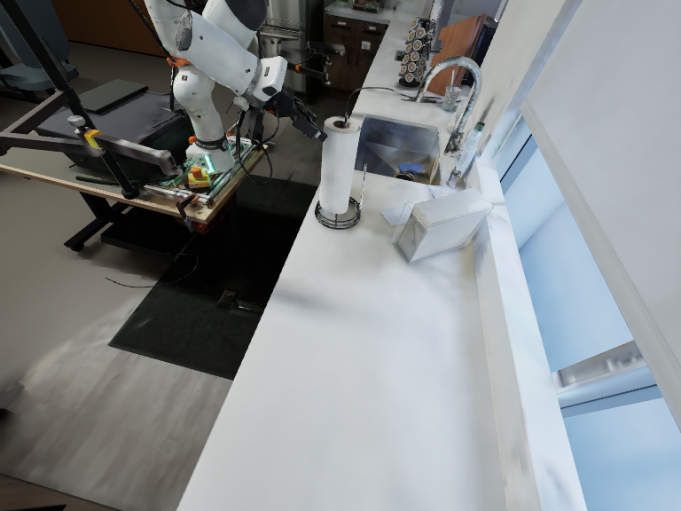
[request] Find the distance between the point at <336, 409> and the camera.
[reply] About 59.2 cm from the camera.
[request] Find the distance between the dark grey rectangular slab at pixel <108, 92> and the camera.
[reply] About 121.6 cm from the camera.
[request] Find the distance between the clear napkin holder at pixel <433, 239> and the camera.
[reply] About 79.3 cm from the camera.
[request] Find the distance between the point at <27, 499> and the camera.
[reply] About 85.3 cm from the camera.
